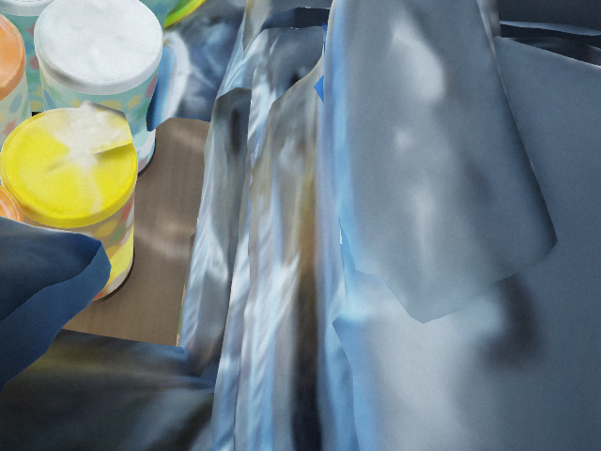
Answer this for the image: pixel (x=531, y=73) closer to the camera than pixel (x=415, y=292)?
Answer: no
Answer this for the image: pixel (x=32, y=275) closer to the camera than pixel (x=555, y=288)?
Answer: no
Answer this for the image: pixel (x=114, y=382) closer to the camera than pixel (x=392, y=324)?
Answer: no
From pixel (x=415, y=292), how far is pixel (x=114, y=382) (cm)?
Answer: 17.5 centimeters
